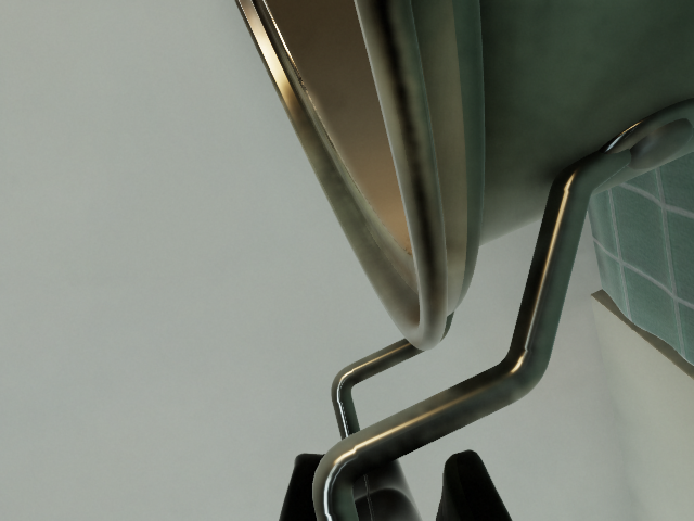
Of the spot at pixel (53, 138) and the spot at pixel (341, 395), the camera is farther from the spot at pixel (53, 138).
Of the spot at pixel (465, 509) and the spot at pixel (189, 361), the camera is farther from the spot at pixel (189, 361).
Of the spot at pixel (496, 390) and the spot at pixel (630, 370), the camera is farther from the spot at pixel (630, 370).
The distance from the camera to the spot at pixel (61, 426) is 32 cm.
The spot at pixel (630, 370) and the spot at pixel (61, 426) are 33 cm apart.
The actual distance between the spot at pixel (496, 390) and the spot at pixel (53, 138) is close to 25 cm.
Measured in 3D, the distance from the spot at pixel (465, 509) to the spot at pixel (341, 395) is 4 cm.
